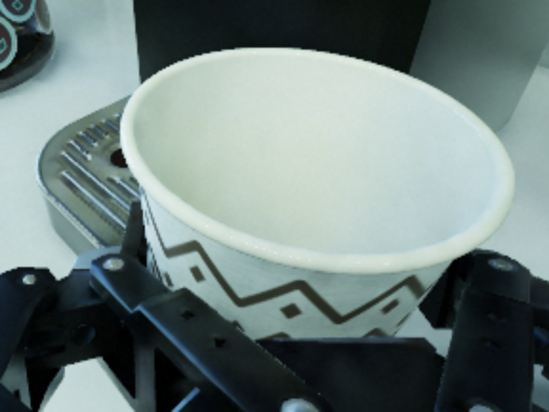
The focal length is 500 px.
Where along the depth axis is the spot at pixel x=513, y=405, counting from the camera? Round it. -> about 8 centimetres
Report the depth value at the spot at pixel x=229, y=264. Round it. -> about 10 centimetres
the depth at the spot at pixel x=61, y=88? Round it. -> about 44 centimetres
